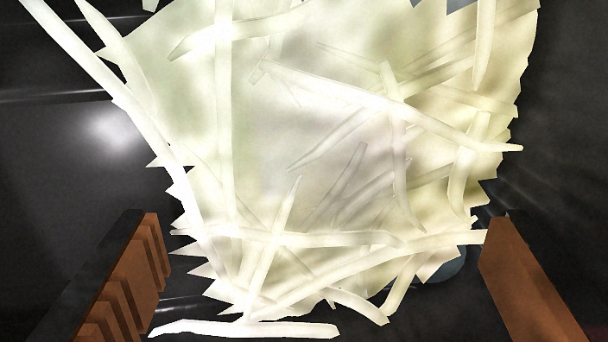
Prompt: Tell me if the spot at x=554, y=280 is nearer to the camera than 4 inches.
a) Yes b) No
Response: a

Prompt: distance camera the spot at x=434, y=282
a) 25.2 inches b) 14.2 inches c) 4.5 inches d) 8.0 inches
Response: c

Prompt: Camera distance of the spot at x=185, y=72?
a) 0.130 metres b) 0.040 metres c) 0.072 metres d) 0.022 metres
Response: c

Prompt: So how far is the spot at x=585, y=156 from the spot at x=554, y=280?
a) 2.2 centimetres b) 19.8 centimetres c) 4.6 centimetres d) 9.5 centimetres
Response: a

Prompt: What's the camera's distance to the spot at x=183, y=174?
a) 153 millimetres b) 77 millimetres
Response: b

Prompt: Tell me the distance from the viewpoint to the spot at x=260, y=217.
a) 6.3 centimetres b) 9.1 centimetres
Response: b

